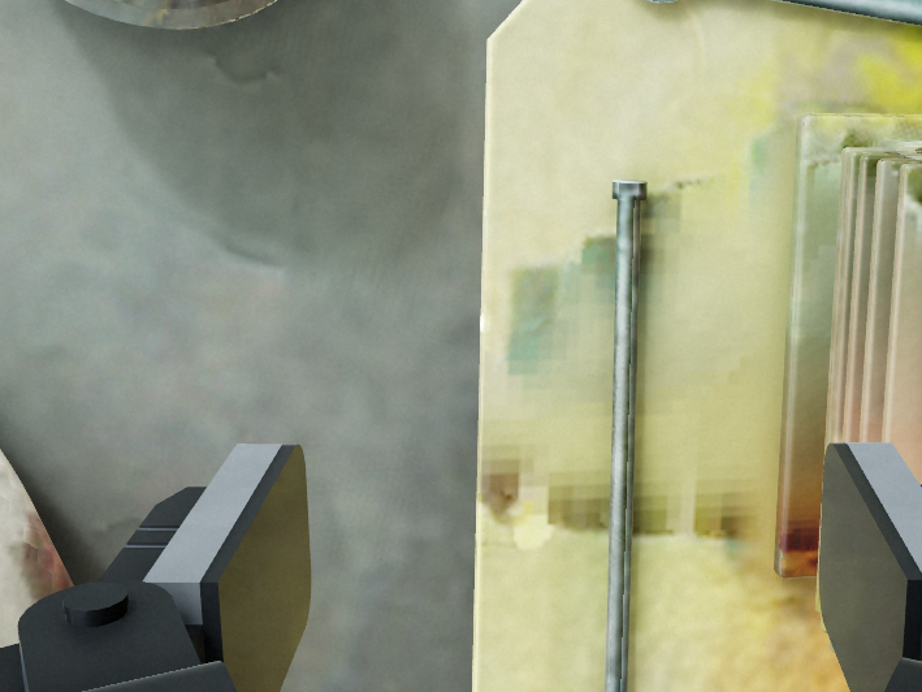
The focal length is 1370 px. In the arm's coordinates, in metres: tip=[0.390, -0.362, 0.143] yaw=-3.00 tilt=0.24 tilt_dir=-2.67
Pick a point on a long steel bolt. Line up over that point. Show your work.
Long steel bolt: pixel (626, 255)
Spot straight below the gripper: (383, 253)
Offset right in the picture ≈ 0.052 m
Offset up in the picture ≈ 0.006 m
Picture right, in the arm's axes = (cos(yaw), sin(yaw)) = (cos(-3.00), sin(-3.00)) = (-0.990, -0.141)
Picture up, in the arm's axes = (-sin(yaw), cos(yaw)) = (0.141, -0.990)
Move = offset right × picture right + offset up × picture up = 0.052 × (-0.990, -0.141) + 0.006 × (0.141, -0.990) = (-0.051, -0.013) m
Target = tip + move = (0.390, -0.362) + (-0.051, -0.013) = (0.339, -0.375) m
Length of the move = √((-0.051)² + (-0.013)²) = 0.053 m
Already lined up (within 0.02 m)? 0.053 ≥ 0.02, so no
